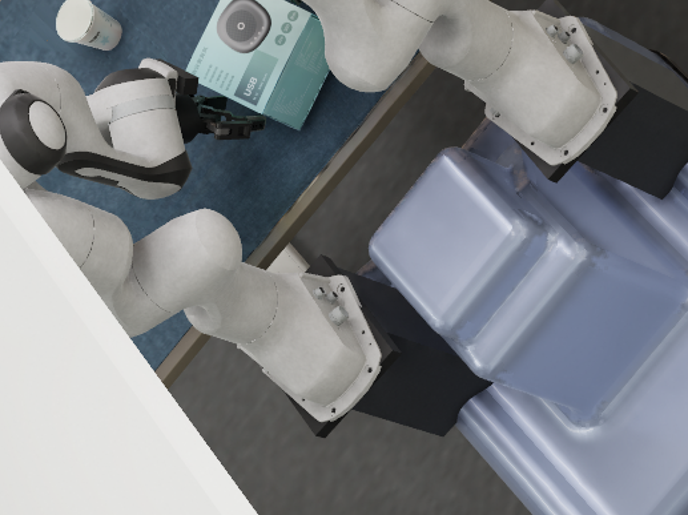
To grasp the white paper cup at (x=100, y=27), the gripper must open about 7 cm.
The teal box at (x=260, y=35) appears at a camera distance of 430 cm.
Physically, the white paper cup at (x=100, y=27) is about 10 cm in length.
